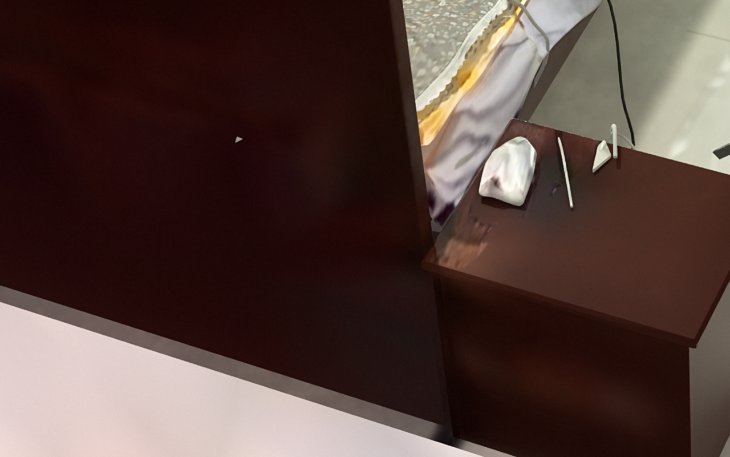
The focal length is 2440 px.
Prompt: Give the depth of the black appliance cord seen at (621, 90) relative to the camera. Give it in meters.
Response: 4.89 m

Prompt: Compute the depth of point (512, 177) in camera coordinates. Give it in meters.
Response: 4.22 m

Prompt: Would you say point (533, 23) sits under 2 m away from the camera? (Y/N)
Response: N

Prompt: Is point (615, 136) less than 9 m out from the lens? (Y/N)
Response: Y

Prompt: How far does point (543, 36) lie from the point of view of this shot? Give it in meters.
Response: 4.58 m

